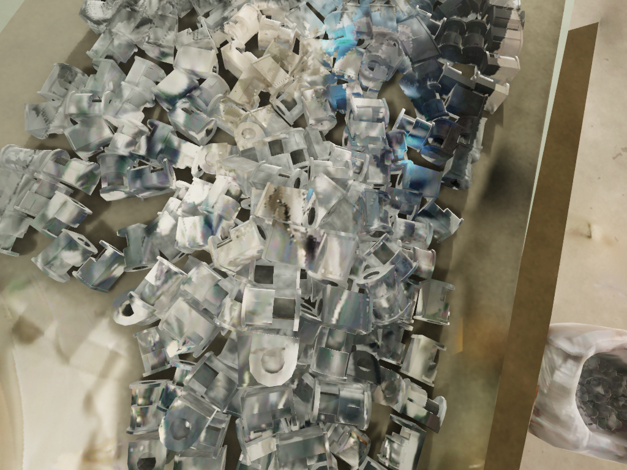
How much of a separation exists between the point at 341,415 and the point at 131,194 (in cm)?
27.6

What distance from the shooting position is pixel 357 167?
1.166 feet

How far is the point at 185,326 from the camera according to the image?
27.4cm

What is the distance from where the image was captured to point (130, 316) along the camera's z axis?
1.000 ft

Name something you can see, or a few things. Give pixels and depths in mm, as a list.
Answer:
- grey metal component [299, 445]: 256 mm

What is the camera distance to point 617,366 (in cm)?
101.1

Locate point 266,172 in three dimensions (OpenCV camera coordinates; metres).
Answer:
(-0.041, -0.053, 0.315)

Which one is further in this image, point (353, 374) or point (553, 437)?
point (553, 437)

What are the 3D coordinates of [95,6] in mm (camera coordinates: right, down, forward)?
(-227, -239, 383)

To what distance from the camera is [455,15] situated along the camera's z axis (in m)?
0.422

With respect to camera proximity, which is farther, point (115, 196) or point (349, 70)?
point (349, 70)

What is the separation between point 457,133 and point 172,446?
0.372m

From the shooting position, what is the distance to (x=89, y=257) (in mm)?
329

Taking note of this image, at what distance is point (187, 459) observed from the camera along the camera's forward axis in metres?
0.291

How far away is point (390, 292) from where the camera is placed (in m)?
0.286

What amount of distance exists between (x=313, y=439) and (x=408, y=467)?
102 mm

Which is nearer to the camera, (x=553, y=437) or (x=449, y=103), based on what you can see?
(x=449, y=103)

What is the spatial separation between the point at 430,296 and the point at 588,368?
0.951 m
